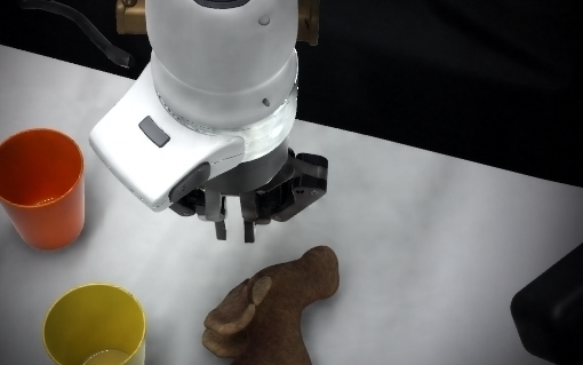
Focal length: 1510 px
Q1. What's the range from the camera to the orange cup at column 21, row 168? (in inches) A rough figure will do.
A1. 49

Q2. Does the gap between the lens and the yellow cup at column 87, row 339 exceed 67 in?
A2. no

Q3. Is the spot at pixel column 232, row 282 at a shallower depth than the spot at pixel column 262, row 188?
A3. no

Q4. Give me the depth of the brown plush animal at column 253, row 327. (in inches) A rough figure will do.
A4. 45

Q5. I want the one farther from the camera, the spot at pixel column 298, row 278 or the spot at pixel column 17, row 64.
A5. spot at pixel column 17, row 64

